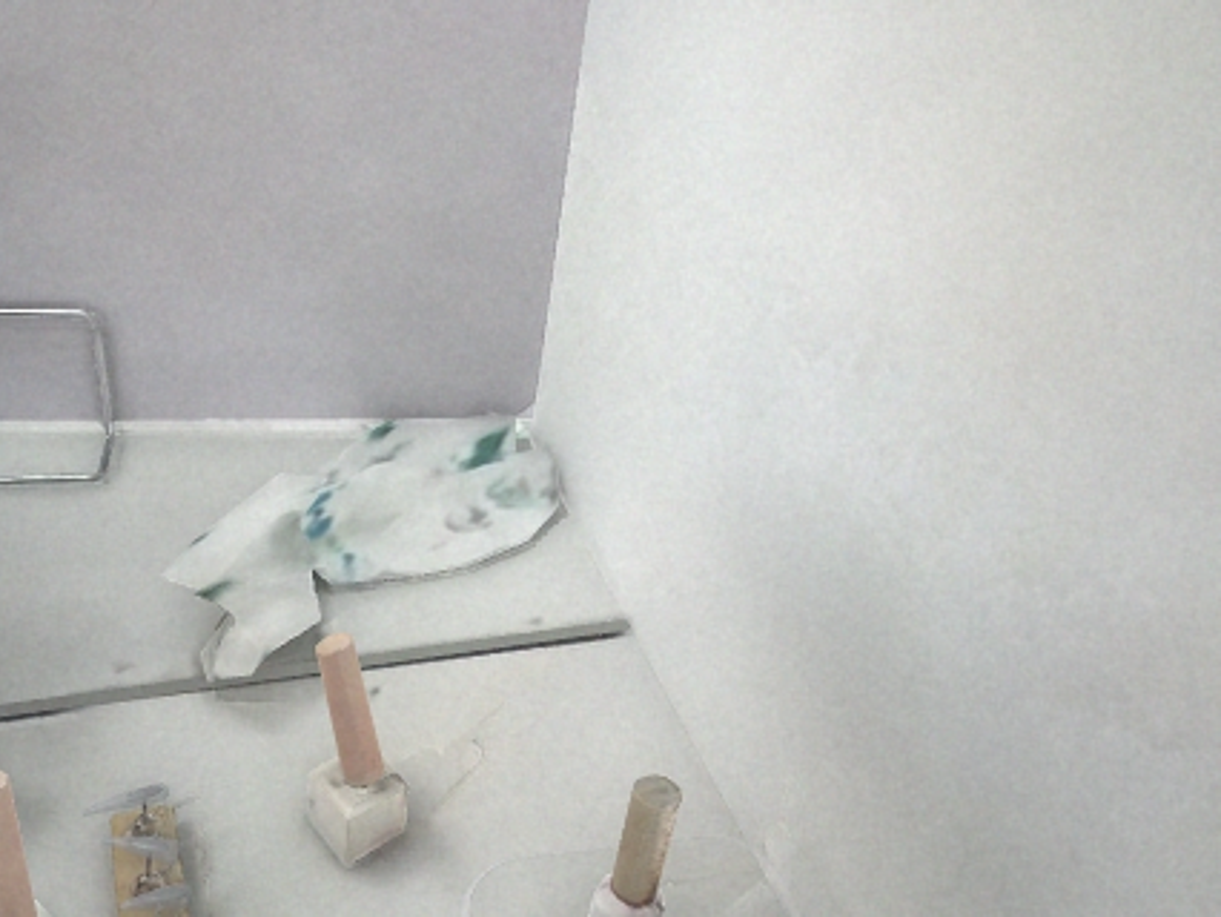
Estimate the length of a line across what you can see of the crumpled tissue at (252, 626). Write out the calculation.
Physical size ≈ 4.8 cm
Endpoints: (212, 633), (320, 616)
Apparent size = √((320 − 212)² + (633 − 616)²) = 109 px
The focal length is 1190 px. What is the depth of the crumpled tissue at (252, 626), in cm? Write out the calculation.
Distance from the camera = focal length × physical size ÷ apparent size = 1190 × 4.8 ÷ 109 = 52.4 cm
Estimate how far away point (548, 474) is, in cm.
63.9
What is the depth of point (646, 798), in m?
0.38
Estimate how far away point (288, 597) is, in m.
0.54
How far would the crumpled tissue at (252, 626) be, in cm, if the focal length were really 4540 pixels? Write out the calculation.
Distance from the camera = focal length × physical size ÷ apparent size = 4540 × 4.8 ÷ 109 = 199.9 cm
